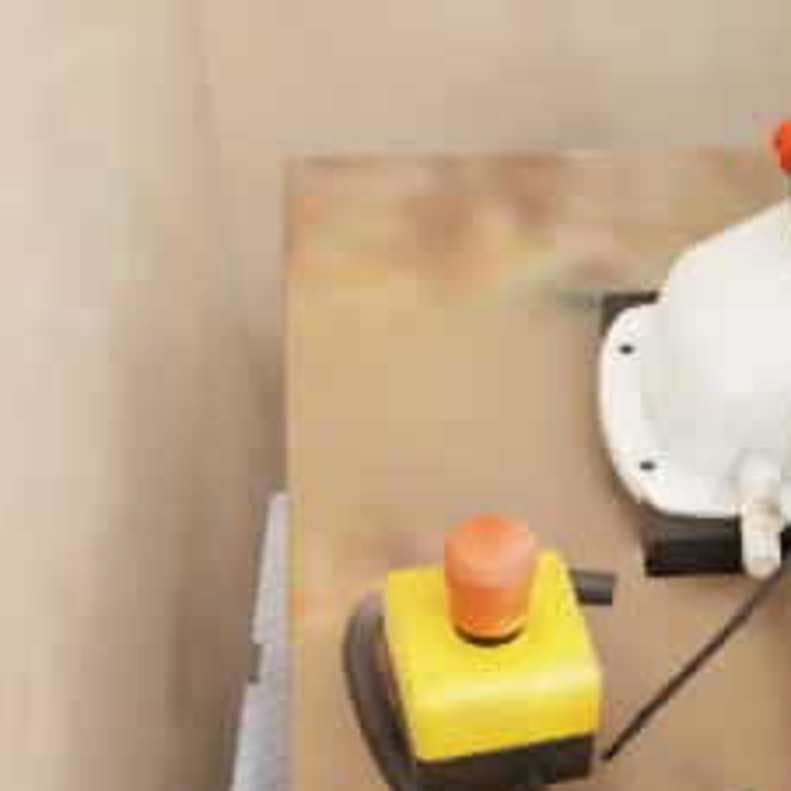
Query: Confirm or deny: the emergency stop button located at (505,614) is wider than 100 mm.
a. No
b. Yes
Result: a
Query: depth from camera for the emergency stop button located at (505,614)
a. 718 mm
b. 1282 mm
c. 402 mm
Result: a
